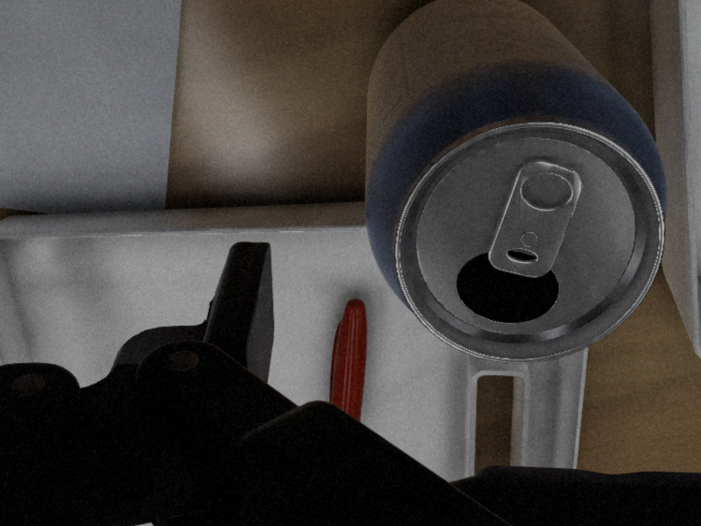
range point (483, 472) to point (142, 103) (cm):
21.6
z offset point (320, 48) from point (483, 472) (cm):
17.6
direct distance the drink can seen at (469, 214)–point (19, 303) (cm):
20.6
